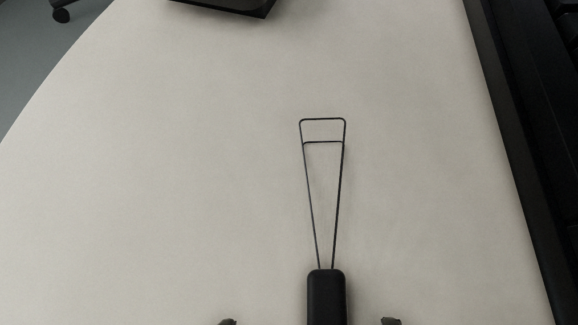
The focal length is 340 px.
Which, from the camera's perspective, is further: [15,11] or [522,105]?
[15,11]

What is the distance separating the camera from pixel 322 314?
102 millimetres

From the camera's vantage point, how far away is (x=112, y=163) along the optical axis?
0.152m

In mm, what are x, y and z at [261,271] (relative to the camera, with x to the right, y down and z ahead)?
(-9, 39, 121)

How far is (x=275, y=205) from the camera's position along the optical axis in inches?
5.25

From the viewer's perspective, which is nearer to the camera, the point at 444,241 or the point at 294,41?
the point at 444,241

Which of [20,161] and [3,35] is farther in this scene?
[3,35]

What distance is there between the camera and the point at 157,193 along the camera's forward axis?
0.142m

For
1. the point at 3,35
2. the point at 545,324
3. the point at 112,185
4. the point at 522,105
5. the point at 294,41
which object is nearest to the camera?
the point at 545,324

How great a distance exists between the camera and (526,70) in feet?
0.417

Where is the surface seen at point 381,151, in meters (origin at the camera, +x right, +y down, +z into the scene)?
(0.039, -0.005, 0.141)

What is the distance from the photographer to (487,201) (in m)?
0.124

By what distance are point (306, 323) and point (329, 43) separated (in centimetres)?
13.4

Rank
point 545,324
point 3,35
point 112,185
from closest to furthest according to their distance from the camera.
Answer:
1. point 545,324
2. point 112,185
3. point 3,35

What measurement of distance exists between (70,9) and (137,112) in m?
1.684

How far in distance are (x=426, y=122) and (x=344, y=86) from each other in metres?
0.041

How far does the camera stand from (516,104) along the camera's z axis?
0.127 meters

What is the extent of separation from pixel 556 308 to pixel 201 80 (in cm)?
16.9

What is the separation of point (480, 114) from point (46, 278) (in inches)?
7.21

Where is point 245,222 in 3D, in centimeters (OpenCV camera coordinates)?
(-1.6, 2.3, 13.1)

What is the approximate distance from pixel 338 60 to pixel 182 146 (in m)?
0.086

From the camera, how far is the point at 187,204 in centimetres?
13.8

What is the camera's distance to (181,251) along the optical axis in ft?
0.421
